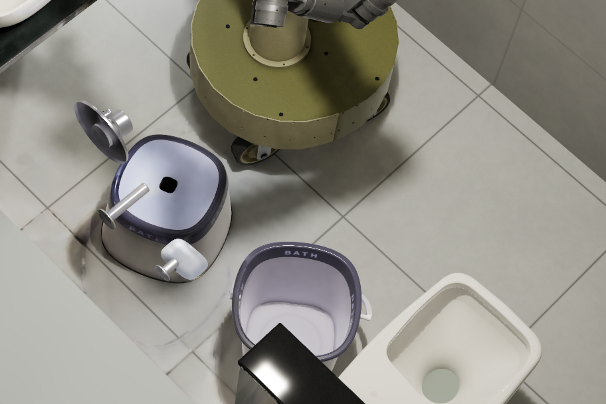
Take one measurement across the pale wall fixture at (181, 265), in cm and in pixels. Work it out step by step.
True span ≈ 11.1 cm
Edge pixels: (163, 247), (194, 278)
Span in pixels = √((194 − 163)² + (278 − 247)²) = 44 px
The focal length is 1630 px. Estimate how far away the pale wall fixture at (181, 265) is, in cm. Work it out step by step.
Depth = focal length × true span ÷ span in pixels = 1630 × 11.1 ÷ 44 = 411.2 cm
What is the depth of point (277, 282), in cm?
446.5
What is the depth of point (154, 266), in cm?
451.5
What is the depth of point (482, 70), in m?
5.00
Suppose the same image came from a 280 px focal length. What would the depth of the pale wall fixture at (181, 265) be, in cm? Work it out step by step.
Depth = focal length × true span ÷ span in pixels = 280 × 11.1 ÷ 44 = 70.6 cm
